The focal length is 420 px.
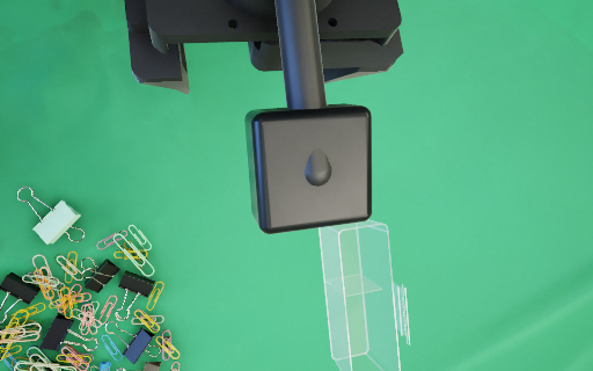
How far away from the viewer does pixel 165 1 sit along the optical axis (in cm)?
15.7

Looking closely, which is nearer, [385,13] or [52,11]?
[385,13]

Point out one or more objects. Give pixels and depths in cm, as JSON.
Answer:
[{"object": "large binder clip", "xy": [64, 216], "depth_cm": 34.7}, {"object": "clear plastic organizer", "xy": [357, 297], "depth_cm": 42.8}, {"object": "dark binder clip", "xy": [141, 335], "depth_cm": 37.2}, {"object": "black binder clip", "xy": [17, 291], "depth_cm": 34.8}]

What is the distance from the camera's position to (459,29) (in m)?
0.439

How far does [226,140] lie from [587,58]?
0.419m

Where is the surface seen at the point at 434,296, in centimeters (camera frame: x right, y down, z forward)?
(14.8, 11.8, 45.0)

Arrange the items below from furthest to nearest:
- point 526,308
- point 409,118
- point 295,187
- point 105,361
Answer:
1. point 526,308
2. point 409,118
3. point 105,361
4. point 295,187

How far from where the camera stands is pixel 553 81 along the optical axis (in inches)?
18.52

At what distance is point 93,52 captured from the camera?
0.358 meters

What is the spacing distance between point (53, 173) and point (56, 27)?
12.1cm

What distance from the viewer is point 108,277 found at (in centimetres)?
36.7

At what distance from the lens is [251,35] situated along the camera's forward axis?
163 millimetres

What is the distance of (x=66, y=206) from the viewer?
349 mm

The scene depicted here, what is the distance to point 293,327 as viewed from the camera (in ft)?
1.361

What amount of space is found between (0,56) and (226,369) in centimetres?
33.4

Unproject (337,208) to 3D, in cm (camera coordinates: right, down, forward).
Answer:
(1.4, 0.8, 14.7)

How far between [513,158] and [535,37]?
0.439 ft

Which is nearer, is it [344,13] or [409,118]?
[344,13]
